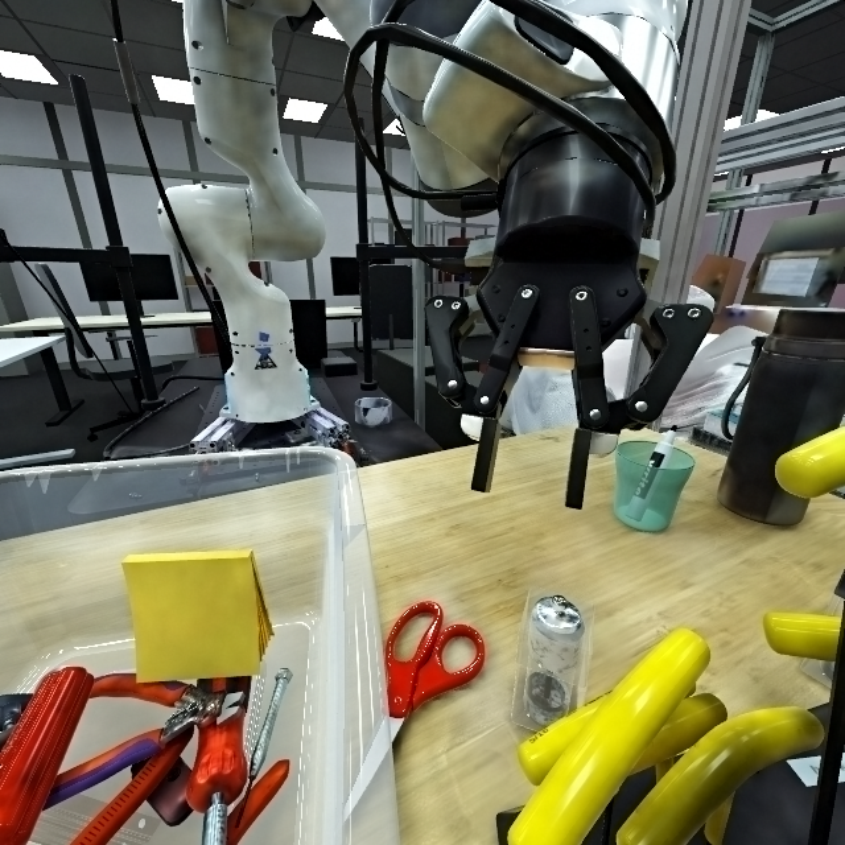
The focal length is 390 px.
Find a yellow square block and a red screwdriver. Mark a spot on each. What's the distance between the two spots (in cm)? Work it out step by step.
Yellow square block: at (219, 598), depth: about 24.3 cm
Red screwdriver: at (64, 708), depth: about 21.6 cm
Offset across the image: about 8.7 cm
Depth offset = 24.3 - 21.6 = 2.7 cm
Straight-line distance = sqrt(offset across the image^2 + depth offset^2) = sqrt(8.7^2 + 2.7^2) = 9.1 cm
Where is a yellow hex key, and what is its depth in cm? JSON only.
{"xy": [553, 823], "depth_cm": 8.8}
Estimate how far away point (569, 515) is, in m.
0.470
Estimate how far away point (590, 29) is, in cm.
17.5
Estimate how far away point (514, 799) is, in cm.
21.5
